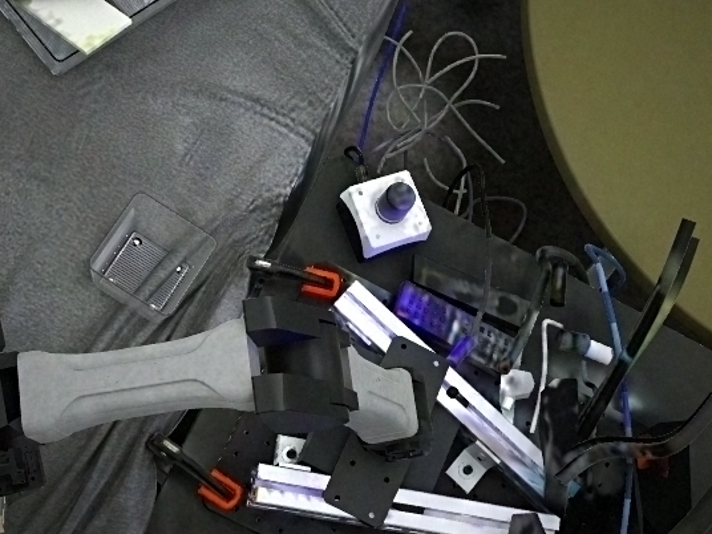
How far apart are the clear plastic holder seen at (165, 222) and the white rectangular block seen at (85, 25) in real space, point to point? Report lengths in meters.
0.24
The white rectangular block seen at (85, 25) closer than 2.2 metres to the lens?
Yes.
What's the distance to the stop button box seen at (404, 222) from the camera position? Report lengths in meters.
1.62
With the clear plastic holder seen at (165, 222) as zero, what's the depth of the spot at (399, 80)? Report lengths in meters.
1.01
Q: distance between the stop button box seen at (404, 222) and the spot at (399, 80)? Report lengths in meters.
0.99
